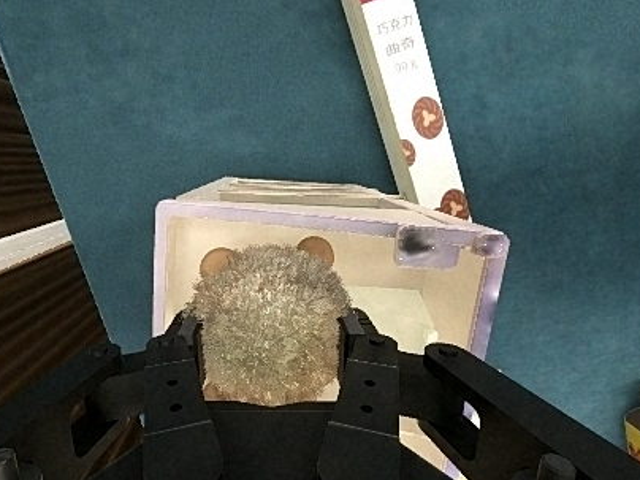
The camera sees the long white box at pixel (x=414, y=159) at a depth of 34.1 cm.
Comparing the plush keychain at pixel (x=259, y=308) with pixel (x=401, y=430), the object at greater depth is pixel (x=401, y=430).
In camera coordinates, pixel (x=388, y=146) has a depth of 36.9 cm.
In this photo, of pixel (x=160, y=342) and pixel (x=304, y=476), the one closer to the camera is pixel (x=304, y=476).
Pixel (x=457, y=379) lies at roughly 9.7 cm from the camera.
